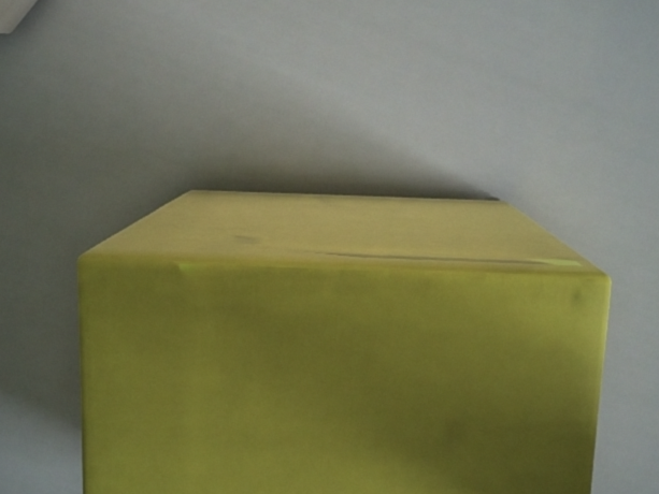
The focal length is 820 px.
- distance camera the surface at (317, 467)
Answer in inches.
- ~3.7 inches.
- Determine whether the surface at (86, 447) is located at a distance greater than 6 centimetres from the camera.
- Yep.
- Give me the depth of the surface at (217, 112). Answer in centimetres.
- ~15.0 centimetres.
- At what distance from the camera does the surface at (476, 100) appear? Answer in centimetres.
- ~14.8 centimetres.
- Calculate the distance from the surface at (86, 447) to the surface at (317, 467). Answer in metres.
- ~0.027 metres.
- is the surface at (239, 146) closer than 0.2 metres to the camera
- Yep.
